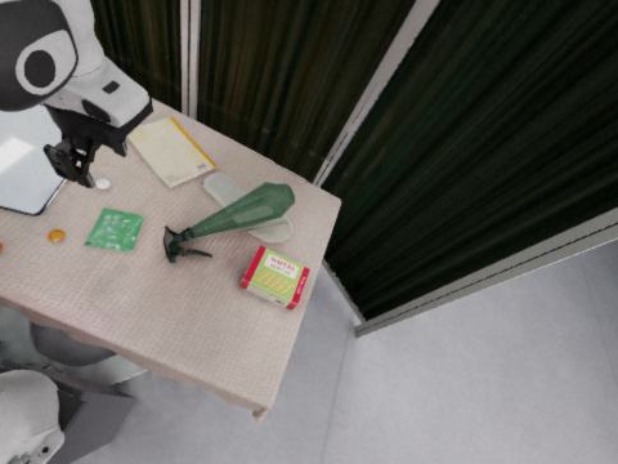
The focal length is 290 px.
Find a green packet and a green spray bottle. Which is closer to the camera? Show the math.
Green packet: at (104, 232), depth: about 64.1 cm
Green spray bottle: at (258, 212), depth: about 72.1 cm
Compare the depths: 64.1 < 72.1
Closer to the camera: green packet
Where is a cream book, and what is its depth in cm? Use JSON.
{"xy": [174, 145], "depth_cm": 81.5}
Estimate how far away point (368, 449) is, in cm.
128.0
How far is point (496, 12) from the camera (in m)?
0.639
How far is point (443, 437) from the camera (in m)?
1.418
